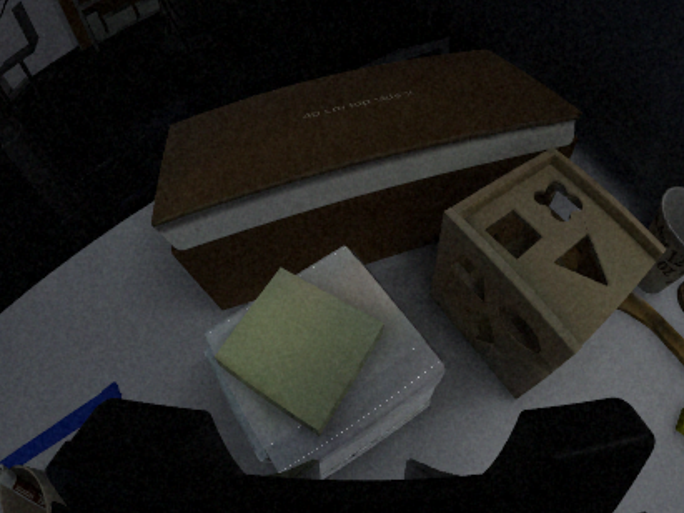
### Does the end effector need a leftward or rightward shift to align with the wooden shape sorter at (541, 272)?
Pretty sure it's right.

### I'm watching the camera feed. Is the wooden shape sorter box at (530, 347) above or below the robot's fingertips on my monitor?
The wooden shape sorter box at (530, 347) appears above the robot's fingertips in the image.

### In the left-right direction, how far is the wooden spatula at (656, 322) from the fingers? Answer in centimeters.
Probably 34.1 centimeters right.

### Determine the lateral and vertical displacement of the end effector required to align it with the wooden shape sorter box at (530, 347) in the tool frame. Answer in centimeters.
It's 12.9 centimeters right and 2.4 centimeters down.

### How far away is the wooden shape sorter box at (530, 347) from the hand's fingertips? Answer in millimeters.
Roughly 182 millimeters.

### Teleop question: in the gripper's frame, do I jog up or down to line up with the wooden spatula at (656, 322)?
It's down.

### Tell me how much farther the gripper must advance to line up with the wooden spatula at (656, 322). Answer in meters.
About 0.201 meters along the axis.

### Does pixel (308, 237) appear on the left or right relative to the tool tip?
Left!

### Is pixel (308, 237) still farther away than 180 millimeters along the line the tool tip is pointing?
Yes.

